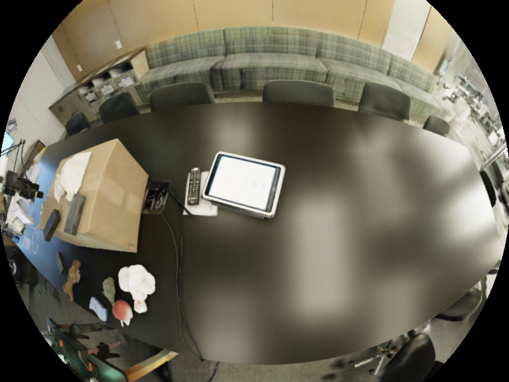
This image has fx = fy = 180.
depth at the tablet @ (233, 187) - 63.0cm.
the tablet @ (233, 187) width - 27.5cm.
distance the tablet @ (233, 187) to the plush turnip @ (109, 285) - 64.9cm.
